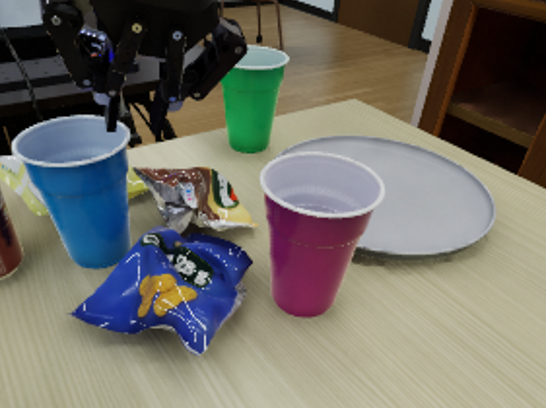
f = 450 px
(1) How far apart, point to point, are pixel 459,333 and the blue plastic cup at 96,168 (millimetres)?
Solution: The distance separating pixel 459,333 and the blue plastic cup at 96,168 is roughly 328 millimeters.
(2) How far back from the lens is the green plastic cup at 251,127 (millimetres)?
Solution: The image puts the green plastic cup at 251,127 at a depth of 609 millimeters.
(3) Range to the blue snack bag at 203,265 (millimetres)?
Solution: The distance between the camera and the blue snack bag at 203,265 comes out to 378 millimeters.
